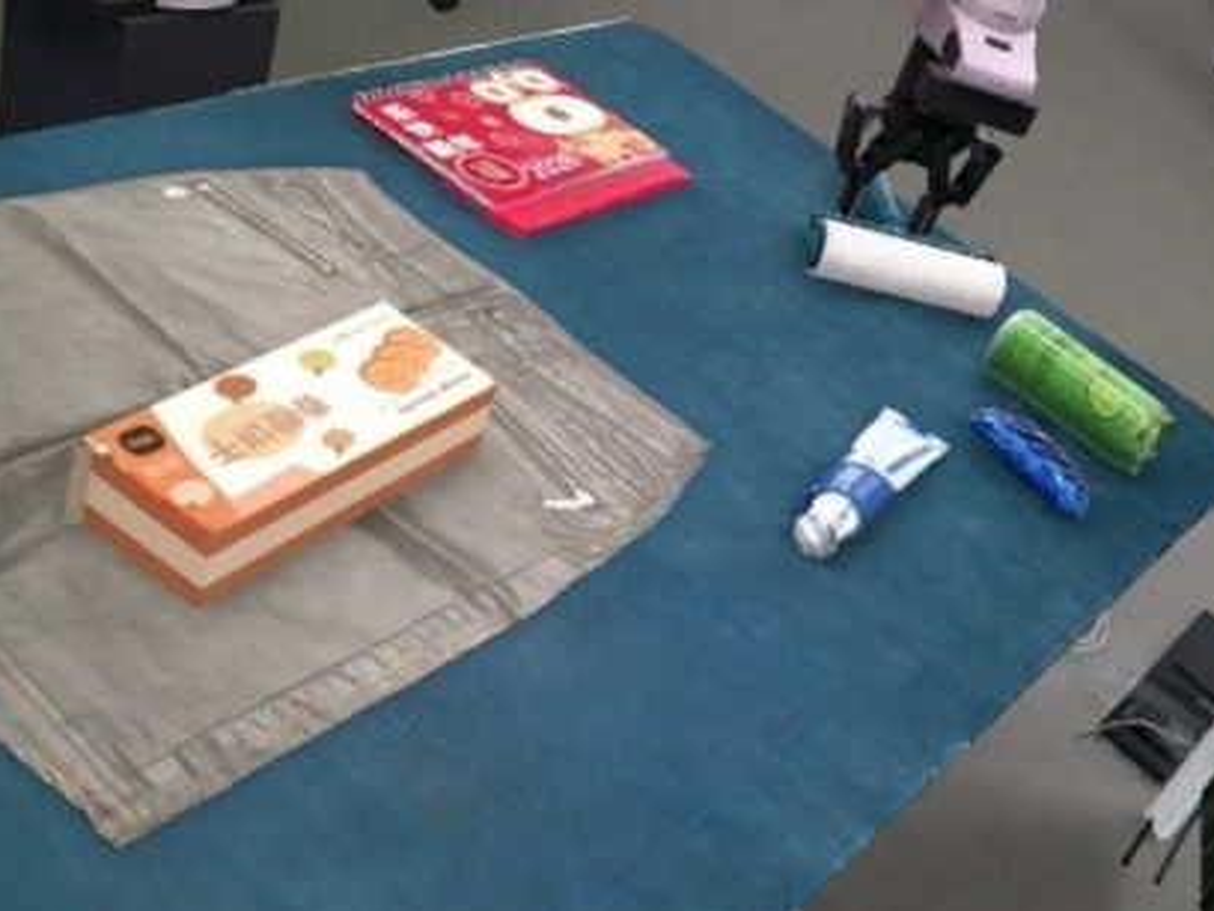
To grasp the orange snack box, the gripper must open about 0.10 m.
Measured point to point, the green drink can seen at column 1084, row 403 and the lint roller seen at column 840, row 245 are 0.23 m apart.
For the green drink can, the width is 0.06 m.
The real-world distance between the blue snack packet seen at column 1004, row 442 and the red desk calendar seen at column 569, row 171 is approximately 0.40 m.
